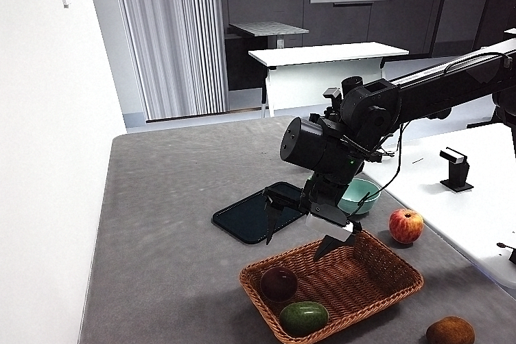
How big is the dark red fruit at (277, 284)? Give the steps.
Actual span ≈ 6.9 cm
Edges: (260, 284), (298, 284)
Apparent span = 298 - 260 = 38 px
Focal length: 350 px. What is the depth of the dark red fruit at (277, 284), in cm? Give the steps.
Distance from the camera = focal length × actual span / apparent span = 350 × 6.9 / 38 = 63.6 cm
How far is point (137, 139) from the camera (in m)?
1.365
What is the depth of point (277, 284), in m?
0.605
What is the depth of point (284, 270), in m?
0.621
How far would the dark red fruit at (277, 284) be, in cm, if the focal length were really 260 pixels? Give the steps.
Distance from the camera = focal length × actual span / apparent span = 260 × 6.9 / 38 = 47.2 cm
